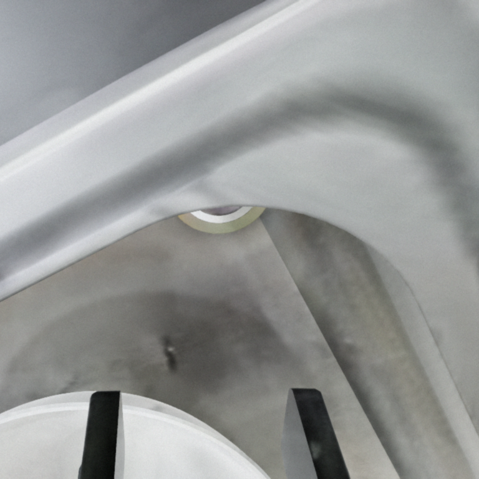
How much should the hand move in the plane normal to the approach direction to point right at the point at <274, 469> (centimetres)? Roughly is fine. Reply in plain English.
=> It needs 5 centimeters right and 16 centimeters down.
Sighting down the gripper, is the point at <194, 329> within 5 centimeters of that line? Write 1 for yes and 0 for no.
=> 0
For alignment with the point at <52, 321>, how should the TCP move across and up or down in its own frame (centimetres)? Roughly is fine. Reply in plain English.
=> Move 6 centimeters left and 7 centimeters down.
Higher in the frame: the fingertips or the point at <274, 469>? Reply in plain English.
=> The fingertips are higher in the frame.
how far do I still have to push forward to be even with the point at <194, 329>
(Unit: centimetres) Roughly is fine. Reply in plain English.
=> Estimated 14 centimeters.
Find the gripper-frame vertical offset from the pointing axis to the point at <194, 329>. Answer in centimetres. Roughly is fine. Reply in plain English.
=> It's 7 centimeters down in the gripper's frame.
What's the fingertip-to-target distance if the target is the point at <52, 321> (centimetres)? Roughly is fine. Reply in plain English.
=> Approximately 17 centimeters.
